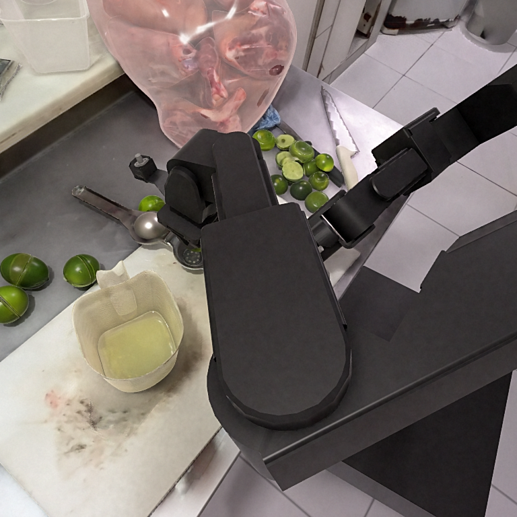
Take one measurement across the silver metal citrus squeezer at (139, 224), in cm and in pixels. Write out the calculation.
True size ≈ 5.1 cm
Opposite edges: (132, 238), (147, 211)
Apparent size = √((147 − 132)² + (238 − 211)²) = 31 px
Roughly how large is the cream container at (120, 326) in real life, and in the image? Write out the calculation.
True size ≈ 16.4 cm
Opposite edges: (103, 270), (153, 385)
Apparent size = √((153 − 103)² + (385 − 270)²) = 125 px
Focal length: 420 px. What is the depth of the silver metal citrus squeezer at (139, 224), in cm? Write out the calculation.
Distance from the camera = focal length × true size ÷ apparent size = 420 × 5.1 ÷ 31 = 69.1 cm
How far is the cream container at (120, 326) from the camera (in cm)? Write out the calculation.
Distance from the camera = focal length × true size ÷ apparent size = 420 × 16.4 ÷ 125 = 55.1 cm
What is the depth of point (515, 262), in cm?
27.7
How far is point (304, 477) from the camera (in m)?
0.272
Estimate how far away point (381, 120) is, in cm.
95.1
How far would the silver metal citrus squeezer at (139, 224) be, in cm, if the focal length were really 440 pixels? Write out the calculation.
Distance from the camera = focal length × true size ÷ apparent size = 440 × 5.1 ÷ 31 = 72.4 cm
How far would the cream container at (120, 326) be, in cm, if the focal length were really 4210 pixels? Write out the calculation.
Distance from the camera = focal length × true size ÷ apparent size = 4210 × 16.4 ÷ 125 = 552.4 cm
